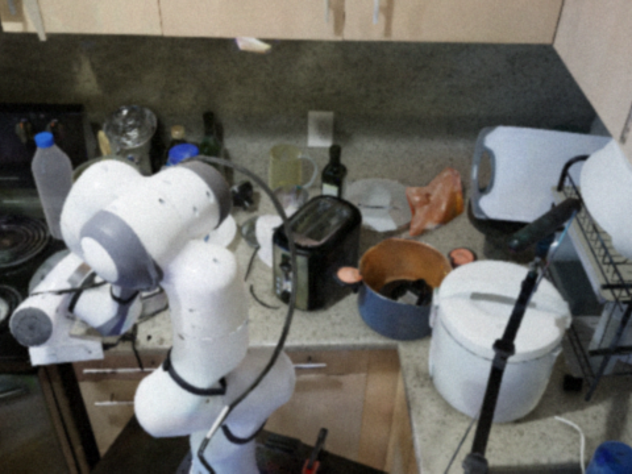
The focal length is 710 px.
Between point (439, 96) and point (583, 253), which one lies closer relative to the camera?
point (583, 253)

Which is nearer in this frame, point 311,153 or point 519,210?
point 519,210

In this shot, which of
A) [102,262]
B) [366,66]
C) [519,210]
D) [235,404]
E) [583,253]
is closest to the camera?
[102,262]

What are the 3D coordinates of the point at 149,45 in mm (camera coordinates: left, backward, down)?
(419, -1812, -483)

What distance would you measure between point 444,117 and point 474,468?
122.0 cm

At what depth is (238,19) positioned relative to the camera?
4.938ft

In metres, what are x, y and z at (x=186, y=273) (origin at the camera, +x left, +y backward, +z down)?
(0.169, -0.938, 0.047)

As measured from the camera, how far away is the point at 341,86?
190.1 centimetres

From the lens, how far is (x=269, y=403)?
3.722ft

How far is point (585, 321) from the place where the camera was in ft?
5.523

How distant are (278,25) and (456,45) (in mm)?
550

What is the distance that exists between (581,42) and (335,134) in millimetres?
771

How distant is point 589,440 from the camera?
1.458m

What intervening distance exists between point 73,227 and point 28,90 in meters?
1.005

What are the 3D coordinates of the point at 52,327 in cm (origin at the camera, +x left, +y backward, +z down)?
(44.1, -121.4, 15.1)

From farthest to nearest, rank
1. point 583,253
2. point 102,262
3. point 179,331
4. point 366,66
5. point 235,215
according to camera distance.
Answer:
point 235,215 > point 366,66 > point 583,253 > point 179,331 > point 102,262

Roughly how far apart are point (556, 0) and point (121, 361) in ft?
4.217

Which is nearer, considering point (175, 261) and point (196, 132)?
point (175, 261)

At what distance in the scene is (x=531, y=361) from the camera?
1.348 m

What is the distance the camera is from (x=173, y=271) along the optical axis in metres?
0.938

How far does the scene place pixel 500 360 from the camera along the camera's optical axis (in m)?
1.092

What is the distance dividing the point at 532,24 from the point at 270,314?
2.943ft

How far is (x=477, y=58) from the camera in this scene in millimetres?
1859
